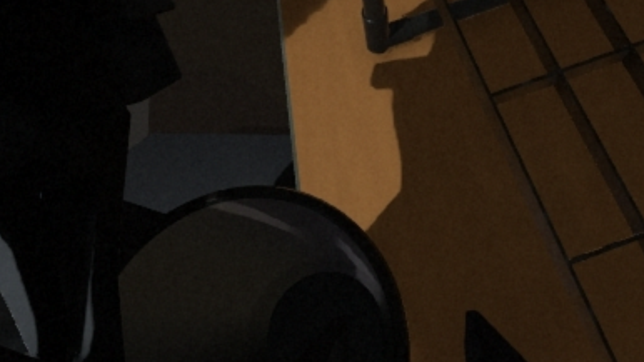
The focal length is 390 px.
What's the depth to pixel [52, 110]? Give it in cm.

8.9 cm

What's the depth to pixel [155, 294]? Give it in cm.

14.3 cm

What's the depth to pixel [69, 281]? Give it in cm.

11.2 cm

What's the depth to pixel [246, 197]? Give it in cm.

12.3 cm

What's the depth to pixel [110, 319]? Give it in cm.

11.8 cm

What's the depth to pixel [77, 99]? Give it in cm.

8.6 cm

